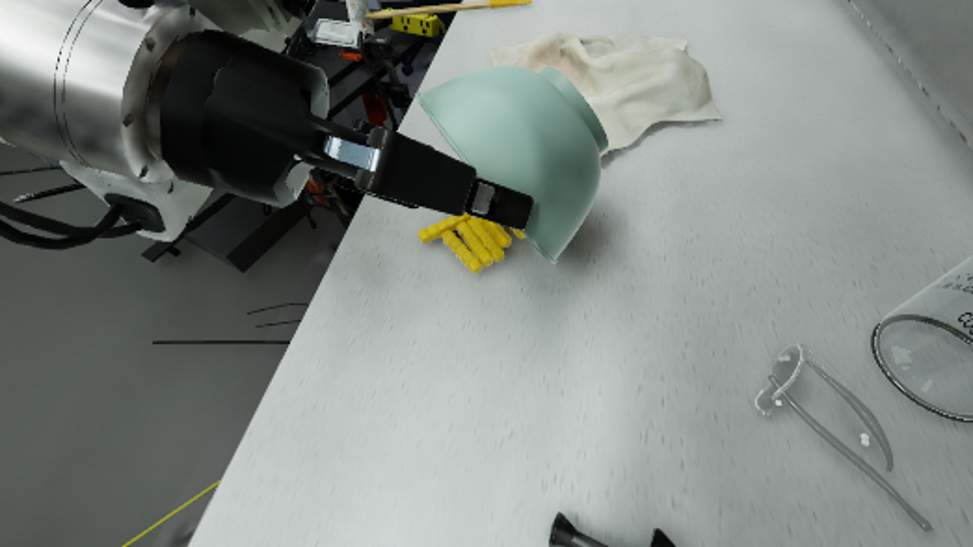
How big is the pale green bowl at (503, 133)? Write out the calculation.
Physical size ≈ 12.2 cm
Edge pixels: (474, 70), (589, 208)
Size in pixels = √((589 − 474)² + (208 − 70)²) = 180 px
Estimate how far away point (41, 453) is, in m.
1.126
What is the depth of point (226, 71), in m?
0.169
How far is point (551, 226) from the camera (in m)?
0.263
